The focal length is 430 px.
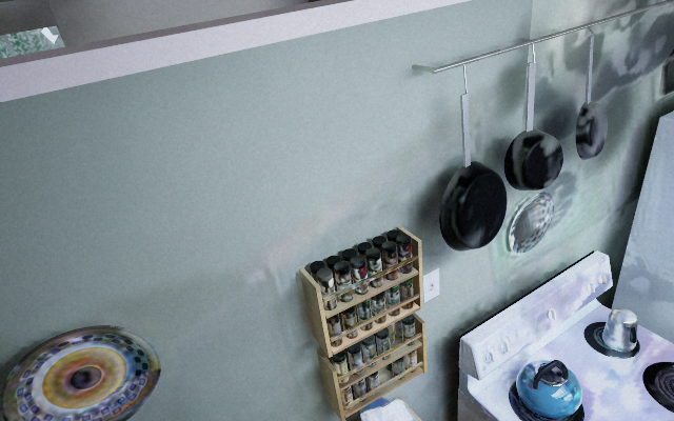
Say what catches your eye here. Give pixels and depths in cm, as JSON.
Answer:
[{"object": "spice rack jar", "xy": [405, 249], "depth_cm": 117.1}, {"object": "hanging frying pan", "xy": [460, 222], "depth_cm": 113.8}, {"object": "blue kettle", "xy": [548, 399], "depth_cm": 139.7}, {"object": "steel coffee pot", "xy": [615, 327], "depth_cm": 159.2}]

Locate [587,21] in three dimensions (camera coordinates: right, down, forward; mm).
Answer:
(795, -601, 1378)

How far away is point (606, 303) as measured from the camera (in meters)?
2.347

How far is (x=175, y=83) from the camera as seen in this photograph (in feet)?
2.660

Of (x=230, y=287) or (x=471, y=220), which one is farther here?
(x=471, y=220)

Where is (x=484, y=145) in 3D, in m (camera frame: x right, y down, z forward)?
(0.457, -0.200, 1.340)

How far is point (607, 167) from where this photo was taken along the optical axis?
179.8 centimetres

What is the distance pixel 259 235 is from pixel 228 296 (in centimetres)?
16.9

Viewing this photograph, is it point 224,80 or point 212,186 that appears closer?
point 224,80

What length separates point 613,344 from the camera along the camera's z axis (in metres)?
1.619

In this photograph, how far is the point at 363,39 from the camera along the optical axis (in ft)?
3.228

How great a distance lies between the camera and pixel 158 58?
76.5 cm

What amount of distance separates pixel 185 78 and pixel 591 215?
176.8cm

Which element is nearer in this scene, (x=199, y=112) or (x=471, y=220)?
(x=199, y=112)

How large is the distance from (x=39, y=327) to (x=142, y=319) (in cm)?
18.7

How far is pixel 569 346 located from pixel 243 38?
1.620 meters

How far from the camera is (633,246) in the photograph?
73.16 inches

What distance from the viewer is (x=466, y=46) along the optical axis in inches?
45.34
